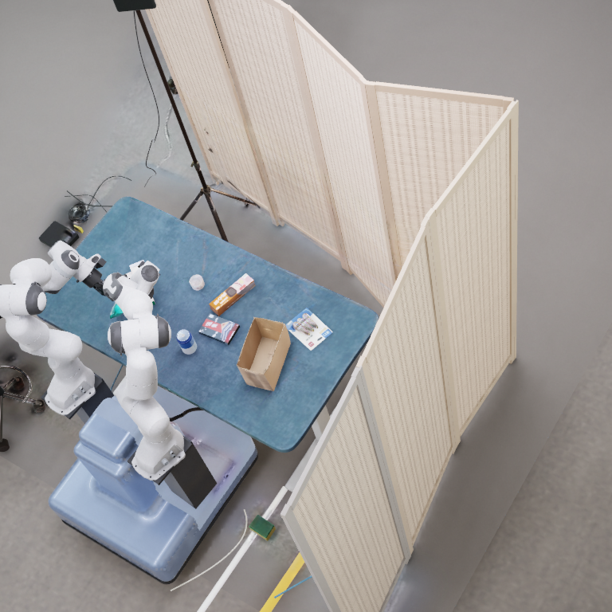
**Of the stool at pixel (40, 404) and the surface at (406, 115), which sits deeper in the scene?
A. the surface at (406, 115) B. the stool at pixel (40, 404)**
B. the stool at pixel (40, 404)

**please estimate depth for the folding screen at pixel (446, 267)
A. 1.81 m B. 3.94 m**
B. 3.94 m

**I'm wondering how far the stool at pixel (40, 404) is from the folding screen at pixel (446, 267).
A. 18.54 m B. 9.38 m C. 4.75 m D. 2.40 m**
D. 2.40 m

